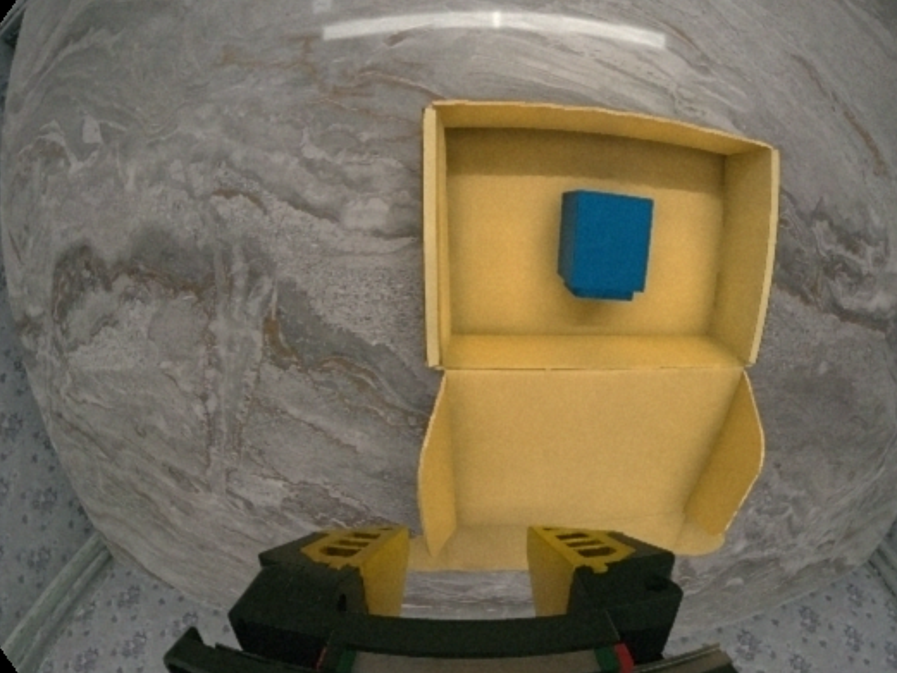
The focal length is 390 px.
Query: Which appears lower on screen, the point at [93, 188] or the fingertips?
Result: The fingertips are lower in the camera image.
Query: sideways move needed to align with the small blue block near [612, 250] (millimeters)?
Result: 56mm right, roughly.
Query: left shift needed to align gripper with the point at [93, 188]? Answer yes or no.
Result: Yes.
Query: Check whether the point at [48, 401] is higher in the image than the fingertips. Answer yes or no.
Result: Yes.
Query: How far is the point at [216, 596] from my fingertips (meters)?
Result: I'd put it at 0.399m.
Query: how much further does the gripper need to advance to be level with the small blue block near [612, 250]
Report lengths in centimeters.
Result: About 1.3cm along the axis.
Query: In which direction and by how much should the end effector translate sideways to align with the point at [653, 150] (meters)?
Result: Looks like 0.088m right.
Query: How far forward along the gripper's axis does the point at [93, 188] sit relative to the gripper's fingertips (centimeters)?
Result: Approx. 4.1cm.
